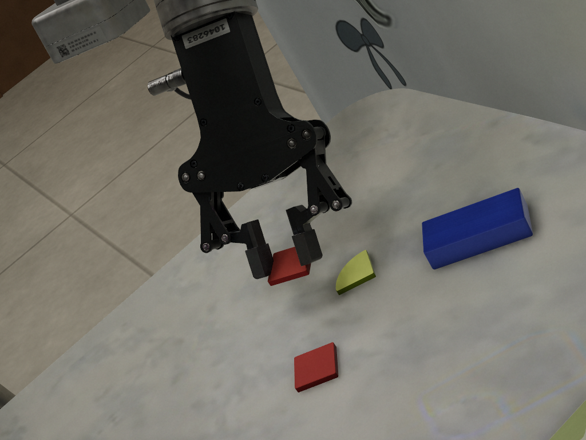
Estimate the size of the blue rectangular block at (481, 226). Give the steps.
Physical size ~ 6.3 cm
Edges: (423, 247), (528, 210)
Size in the image = sqrt((528 - 423)**2 + (247 - 210)**2) = 111 px
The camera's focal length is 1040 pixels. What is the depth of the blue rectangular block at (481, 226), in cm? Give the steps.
Distance from the camera = focal length * physical size / size in the image = 1040 * 6.3 / 111 = 59.0 cm
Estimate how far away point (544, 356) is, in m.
0.519
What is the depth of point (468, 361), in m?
0.541
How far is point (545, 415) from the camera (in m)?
0.491
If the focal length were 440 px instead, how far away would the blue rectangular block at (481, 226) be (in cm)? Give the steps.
Distance from the camera = focal length * physical size / size in the image = 440 * 6.3 / 111 = 25.0 cm
